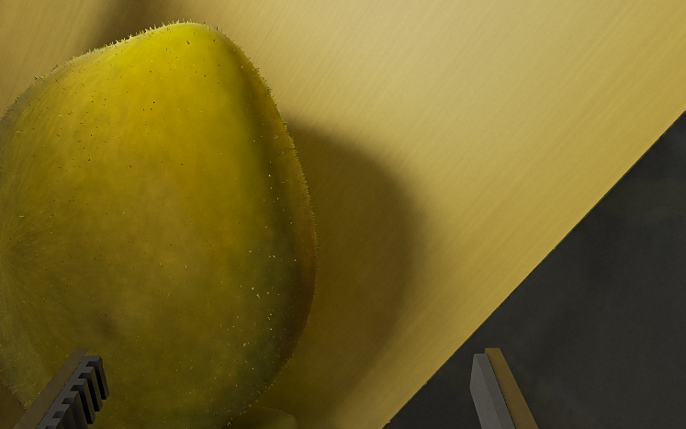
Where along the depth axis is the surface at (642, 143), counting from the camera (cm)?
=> 20.4
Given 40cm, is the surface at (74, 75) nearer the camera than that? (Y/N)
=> Y
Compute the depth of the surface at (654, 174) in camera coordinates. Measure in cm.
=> 84.9
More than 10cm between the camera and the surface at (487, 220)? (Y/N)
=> Y
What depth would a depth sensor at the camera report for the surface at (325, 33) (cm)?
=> 26.8
